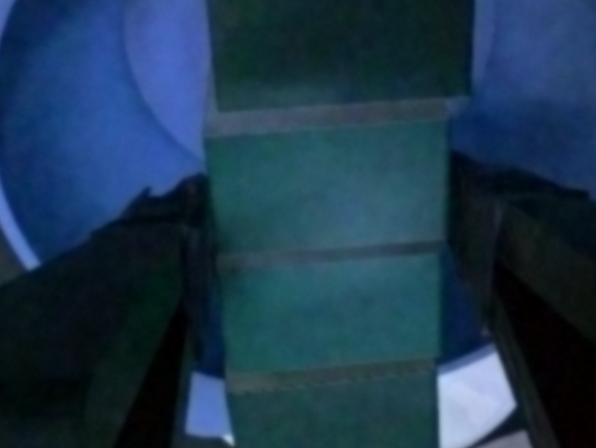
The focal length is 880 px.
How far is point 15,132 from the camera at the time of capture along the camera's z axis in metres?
0.160

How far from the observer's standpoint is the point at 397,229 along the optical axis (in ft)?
0.438

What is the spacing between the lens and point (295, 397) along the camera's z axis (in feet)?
0.485

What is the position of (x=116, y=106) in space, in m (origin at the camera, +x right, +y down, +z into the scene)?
(-0.040, -0.026, 0.193)

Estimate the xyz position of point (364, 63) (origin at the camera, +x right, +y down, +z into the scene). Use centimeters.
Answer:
(0.9, -2.2, 12.0)

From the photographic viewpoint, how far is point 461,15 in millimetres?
117

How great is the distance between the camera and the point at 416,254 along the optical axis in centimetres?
13.6

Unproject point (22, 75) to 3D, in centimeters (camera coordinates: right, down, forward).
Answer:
(-5.0, -2.7, 16.1)

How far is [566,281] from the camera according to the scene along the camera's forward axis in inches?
3.99

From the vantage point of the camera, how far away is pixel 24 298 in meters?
0.094

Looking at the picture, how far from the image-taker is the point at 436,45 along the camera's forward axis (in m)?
0.119

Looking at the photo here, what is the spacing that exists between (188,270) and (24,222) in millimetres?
52

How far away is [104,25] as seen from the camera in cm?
18.3

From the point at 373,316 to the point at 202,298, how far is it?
0.095 feet
